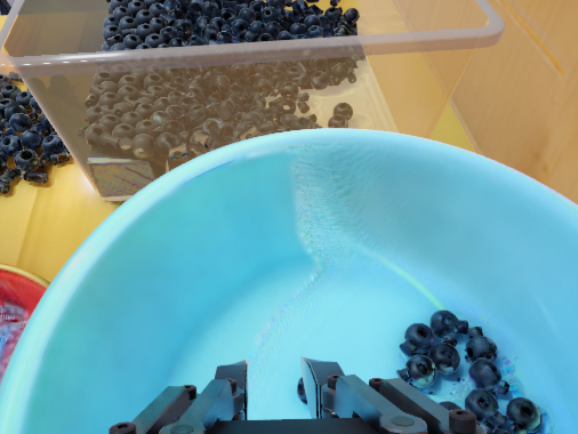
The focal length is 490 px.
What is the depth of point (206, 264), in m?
0.300
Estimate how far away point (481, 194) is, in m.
0.283
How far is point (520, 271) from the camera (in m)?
0.280
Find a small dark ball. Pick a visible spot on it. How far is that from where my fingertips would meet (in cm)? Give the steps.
Where the fingertips would meet: pixel (274, 363), depth ≈ 22.4 cm
Small dark ball: pixel (483, 377), depth ≈ 27.5 cm
Forward = object depth - fingertip depth = 27.5 - 22.4 = 5.1 cm
Right of the fingertips ≈ 11.9 cm
Down from the fingertips ≈ 2.6 cm
Straight-line distance = √(forward² + right² + down²) = √(5.1² + 11.9² + 2.6²) = 13.2 cm
